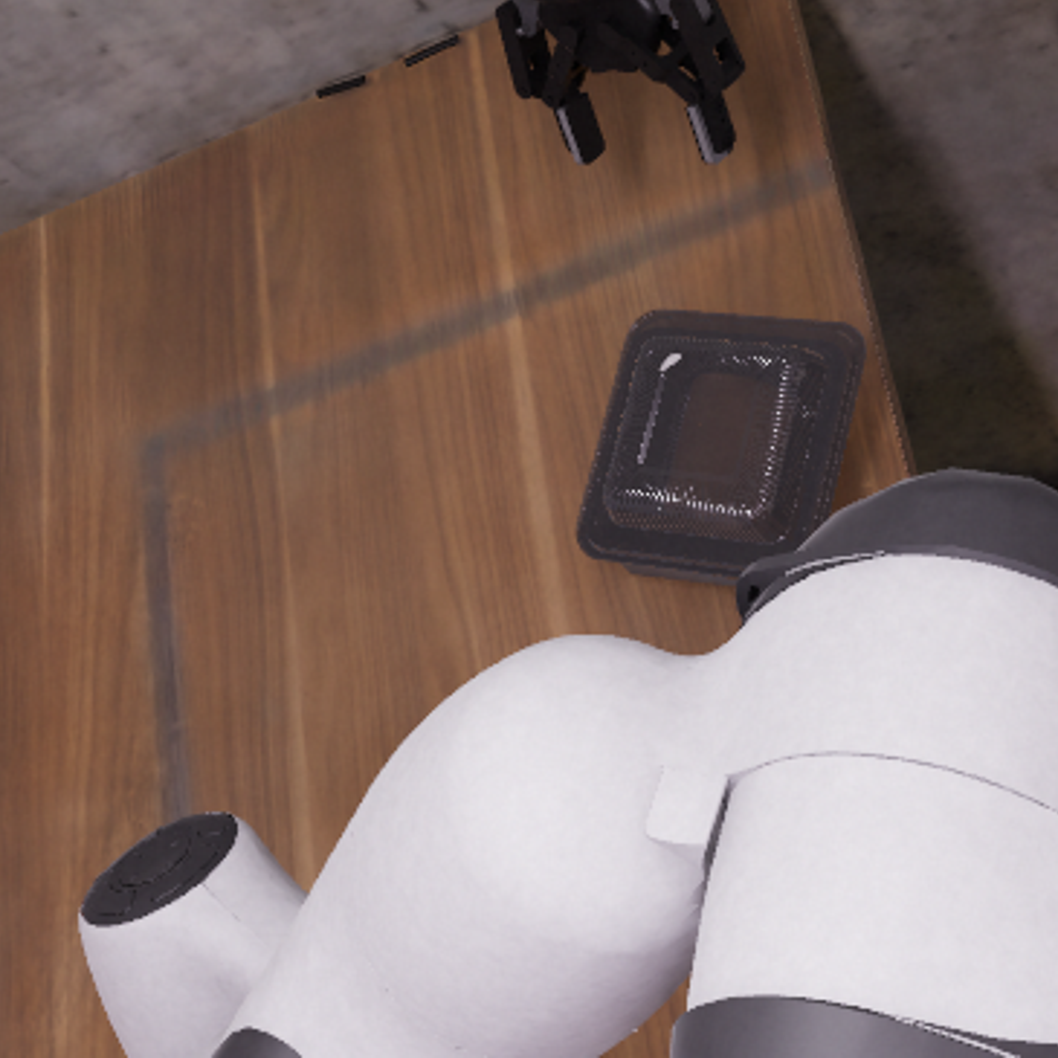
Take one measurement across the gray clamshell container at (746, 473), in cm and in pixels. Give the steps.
Physical size ~ 15.3 cm
Edges: (688, 579), (752, 316)
Apparent size = sqrt((752 - 688)**2 + (579 - 316)**2) = 271 px
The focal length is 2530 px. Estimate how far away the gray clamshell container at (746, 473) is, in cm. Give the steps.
Depth = focal length * physical size / apparent size = 2530 * 15.3 / 271 = 142.8 cm
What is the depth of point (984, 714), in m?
0.646
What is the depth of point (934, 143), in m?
1.885
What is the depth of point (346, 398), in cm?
159.2
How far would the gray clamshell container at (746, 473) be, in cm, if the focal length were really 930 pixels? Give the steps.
Depth = focal length * physical size / apparent size = 930 * 15.3 / 271 = 52.5 cm
